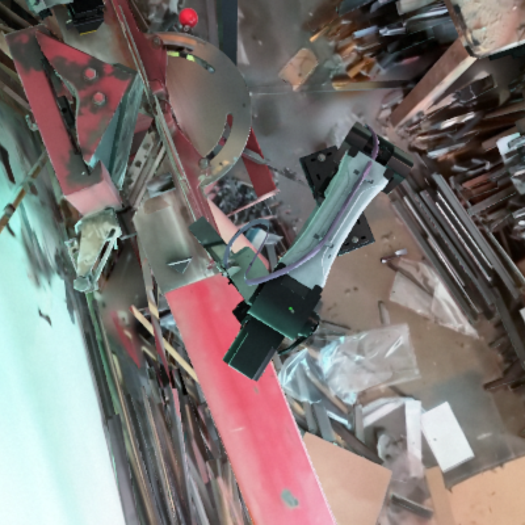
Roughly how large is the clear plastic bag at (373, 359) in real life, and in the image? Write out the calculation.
True size: about 30.2 cm
Edge pixels: (324, 370), (410, 352)
Size in pixels = sqrt((410 - 324)^2 + (370 - 352)^2) = 88 px
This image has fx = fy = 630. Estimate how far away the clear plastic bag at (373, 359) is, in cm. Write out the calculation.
Depth = focal length * true size / size in pixels = 630 * 30.2 / 88 = 216.2 cm
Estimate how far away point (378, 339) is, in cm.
210.0
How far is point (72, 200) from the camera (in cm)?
106.6
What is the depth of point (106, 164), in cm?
111.7
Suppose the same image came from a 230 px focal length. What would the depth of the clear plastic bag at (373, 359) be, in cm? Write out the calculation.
Depth = focal length * true size / size in pixels = 230 * 30.2 / 88 = 78.9 cm
